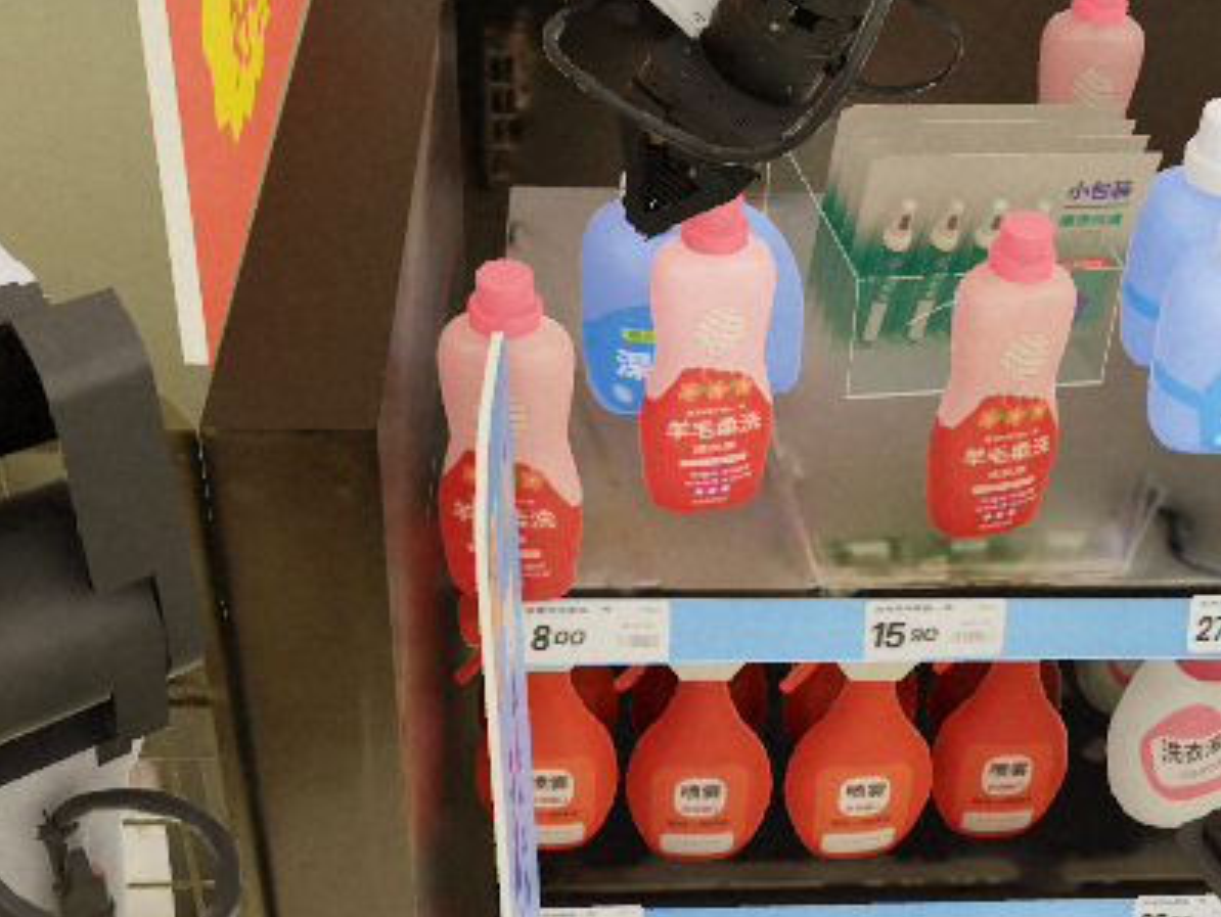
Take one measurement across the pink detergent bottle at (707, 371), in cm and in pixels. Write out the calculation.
Physical size: about 6.5 cm
Edges: (650, 371), (766, 373)
Size in pixels = sqrt((766 - 650)^2 + (373 - 371)^2) = 116 px
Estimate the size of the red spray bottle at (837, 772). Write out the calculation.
Physical size: about 9.5 cm
Edges: (785, 772), (931, 772)
Size in pixels = 931 - 785 = 146 px
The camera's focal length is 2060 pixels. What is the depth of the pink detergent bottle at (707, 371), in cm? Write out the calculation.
Depth = focal length * physical size / size in pixels = 2060 * 6.5 / 116 = 115.4 cm
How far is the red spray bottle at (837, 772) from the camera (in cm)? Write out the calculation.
Depth = focal length * physical size / size in pixels = 2060 * 9.5 / 146 = 134.0 cm
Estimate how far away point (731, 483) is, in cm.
119.2
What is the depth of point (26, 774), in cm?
56.6
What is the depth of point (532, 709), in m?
1.266
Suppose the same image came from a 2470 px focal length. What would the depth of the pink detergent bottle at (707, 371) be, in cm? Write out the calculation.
Depth = focal length * physical size / size in pixels = 2470 * 6.5 / 116 = 138.4 cm
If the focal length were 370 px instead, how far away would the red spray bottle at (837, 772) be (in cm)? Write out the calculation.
Depth = focal length * physical size / size in pixels = 370 * 9.5 / 146 = 24.1 cm
